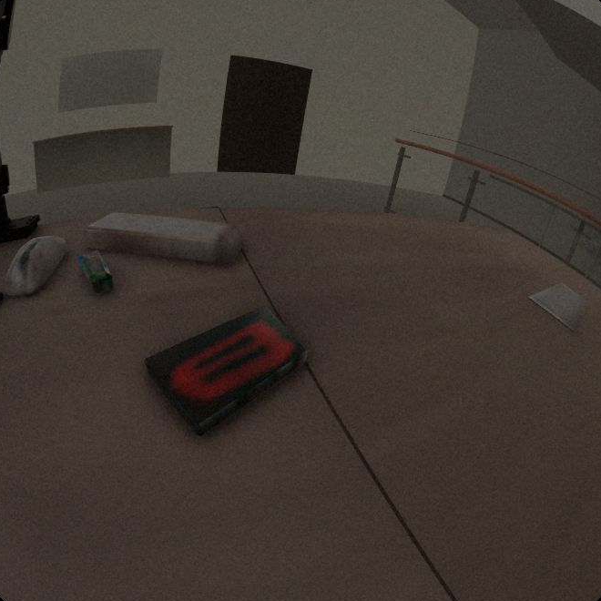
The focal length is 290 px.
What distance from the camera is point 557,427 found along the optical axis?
0.672ft

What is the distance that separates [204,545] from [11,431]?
168mm

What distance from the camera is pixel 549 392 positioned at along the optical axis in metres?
0.249

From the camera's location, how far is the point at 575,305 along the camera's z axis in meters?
0.507

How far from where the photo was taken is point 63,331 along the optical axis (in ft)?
0.723

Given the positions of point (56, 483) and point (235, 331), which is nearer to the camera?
point (56, 483)

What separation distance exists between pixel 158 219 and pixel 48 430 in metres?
0.348

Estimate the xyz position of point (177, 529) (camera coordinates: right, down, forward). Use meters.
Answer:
(-0.069, 0.129, 0.118)

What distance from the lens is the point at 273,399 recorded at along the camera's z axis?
21.4 cm

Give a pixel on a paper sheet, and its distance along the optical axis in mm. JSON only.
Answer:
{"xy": [559, 296], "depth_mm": 529}

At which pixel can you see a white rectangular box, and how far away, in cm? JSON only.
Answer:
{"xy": [179, 239], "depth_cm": 35.7}

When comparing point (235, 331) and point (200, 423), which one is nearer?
point (200, 423)

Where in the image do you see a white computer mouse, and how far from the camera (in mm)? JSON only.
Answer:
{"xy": [36, 269], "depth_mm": 257}

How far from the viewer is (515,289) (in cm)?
49.9

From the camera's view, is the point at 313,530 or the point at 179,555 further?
the point at 313,530

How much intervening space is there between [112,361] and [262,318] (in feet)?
0.472

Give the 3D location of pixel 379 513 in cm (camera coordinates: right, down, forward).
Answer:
(5.0, 13.4, 14.5)

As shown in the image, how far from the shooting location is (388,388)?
239 mm

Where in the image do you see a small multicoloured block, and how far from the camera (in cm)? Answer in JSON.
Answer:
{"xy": [98, 285], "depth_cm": 27.3}

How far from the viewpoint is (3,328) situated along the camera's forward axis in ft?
0.646

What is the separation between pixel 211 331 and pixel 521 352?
38.4cm
